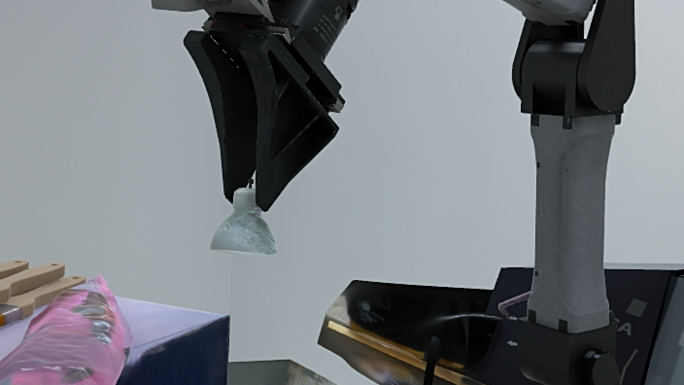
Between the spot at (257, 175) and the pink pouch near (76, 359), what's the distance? 23.6 cm
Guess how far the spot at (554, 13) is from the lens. 86.4 cm
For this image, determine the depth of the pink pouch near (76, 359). 50.4 cm
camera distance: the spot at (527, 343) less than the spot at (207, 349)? no
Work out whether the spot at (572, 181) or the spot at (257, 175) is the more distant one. the spot at (572, 181)
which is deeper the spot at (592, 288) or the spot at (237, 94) the spot at (592, 288)
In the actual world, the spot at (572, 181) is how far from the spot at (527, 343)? 16.3 cm
